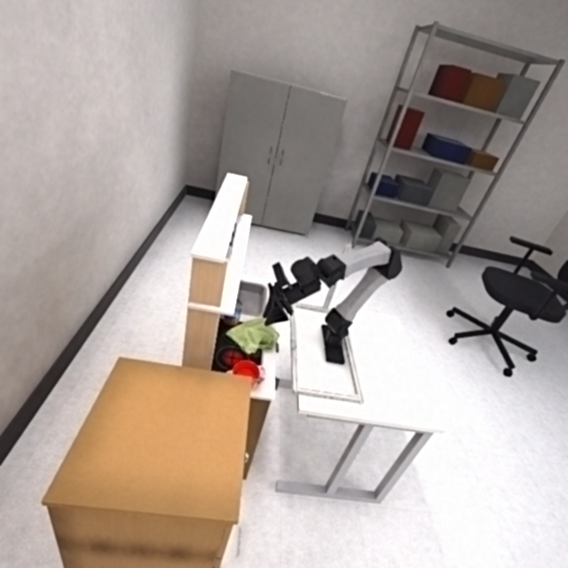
In this photo, of the surface at x=521, y=412 and the green cloth at x=248, y=342, the one closer to the camera is the green cloth at x=248, y=342.
In this photo, of the surface at x=229, y=328 and the surface at x=417, y=352, the one closer to the camera is the surface at x=229, y=328.
In this photo, of the surface at x=211, y=469 and the surface at x=90, y=84, the one closer to the camera is the surface at x=211, y=469.
